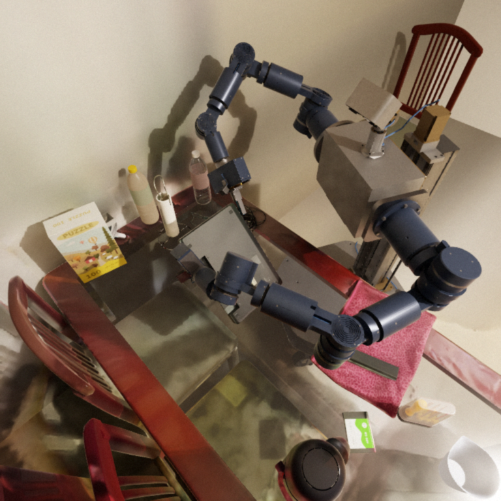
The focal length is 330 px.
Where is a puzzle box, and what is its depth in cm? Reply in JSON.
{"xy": [89, 244], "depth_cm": 111.4}
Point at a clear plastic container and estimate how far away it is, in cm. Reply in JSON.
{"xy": [430, 417], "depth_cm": 85.6}
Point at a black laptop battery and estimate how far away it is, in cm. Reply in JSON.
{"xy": [384, 368], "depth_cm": 98.5}
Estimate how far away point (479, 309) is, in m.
1.995
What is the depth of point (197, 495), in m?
0.838
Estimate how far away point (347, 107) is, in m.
2.244
